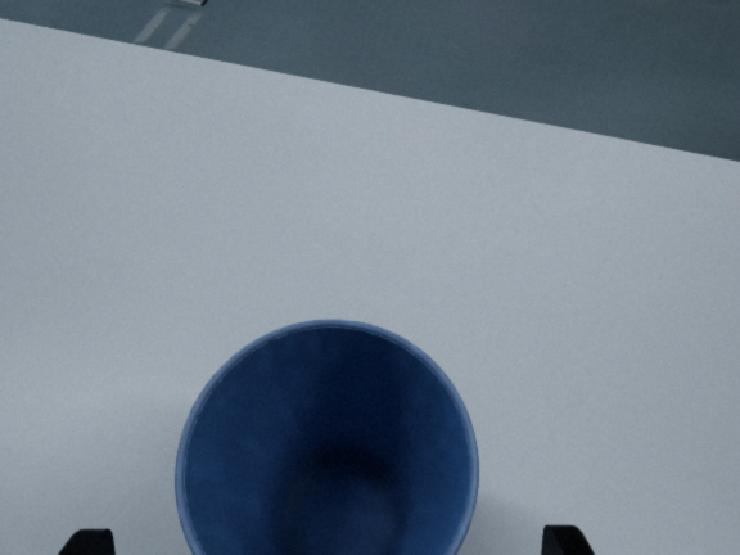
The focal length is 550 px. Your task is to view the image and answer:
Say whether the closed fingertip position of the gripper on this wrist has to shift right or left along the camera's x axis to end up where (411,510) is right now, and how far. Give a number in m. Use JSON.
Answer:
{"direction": "right", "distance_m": 0.025}

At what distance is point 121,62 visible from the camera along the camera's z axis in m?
0.383

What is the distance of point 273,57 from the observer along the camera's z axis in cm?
155.2

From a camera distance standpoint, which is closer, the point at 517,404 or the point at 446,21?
the point at 517,404

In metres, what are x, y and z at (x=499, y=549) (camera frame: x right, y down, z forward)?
(0.053, 0.112, 0.226)

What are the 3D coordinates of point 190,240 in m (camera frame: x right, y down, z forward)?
(-0.100, -0.021, 0.304)

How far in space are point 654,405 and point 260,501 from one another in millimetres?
185

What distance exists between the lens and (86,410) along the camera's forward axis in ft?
0.830

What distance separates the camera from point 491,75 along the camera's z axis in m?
1.523

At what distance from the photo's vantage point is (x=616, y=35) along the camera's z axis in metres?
1.624

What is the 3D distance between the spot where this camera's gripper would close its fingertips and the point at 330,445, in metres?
0.112

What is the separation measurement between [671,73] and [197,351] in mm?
1680

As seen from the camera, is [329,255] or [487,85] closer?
[329,255]

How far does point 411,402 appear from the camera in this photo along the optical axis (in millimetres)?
177

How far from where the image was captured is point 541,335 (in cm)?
27.7

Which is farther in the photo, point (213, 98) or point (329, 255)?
point (213, 98)

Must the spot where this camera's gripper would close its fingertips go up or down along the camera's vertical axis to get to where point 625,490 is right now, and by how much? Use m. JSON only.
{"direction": "down", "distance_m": 0.038}

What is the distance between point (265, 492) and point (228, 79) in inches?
11.07

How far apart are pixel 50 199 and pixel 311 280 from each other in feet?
0.542

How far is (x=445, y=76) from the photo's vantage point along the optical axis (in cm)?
151.8

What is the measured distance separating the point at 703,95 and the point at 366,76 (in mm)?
912

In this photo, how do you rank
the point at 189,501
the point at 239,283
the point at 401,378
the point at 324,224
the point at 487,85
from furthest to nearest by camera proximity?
1. the point at 487,85
2. the point at 324,224
3. the point at 239,283
4. the point at 401,378
5. the point at 189,501

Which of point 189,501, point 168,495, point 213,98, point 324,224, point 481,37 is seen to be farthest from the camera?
point 481,37

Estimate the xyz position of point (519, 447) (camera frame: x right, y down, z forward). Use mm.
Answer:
(67, 77, 248)

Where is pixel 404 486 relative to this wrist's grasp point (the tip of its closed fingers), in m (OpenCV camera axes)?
(0.022, 0.030, 0.099)

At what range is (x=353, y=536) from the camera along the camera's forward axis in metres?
0.221

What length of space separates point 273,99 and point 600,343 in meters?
0.253
